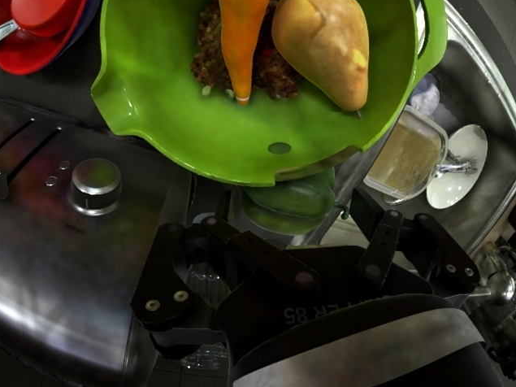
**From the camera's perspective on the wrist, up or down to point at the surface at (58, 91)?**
up

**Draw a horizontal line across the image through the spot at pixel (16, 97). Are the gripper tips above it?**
no

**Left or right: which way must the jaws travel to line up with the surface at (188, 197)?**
left

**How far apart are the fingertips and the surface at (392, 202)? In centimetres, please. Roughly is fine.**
approximately 42 centimeters

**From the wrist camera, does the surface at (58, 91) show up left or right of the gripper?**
left

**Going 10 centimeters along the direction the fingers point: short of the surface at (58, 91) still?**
no

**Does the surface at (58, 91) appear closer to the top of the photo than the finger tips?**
yes

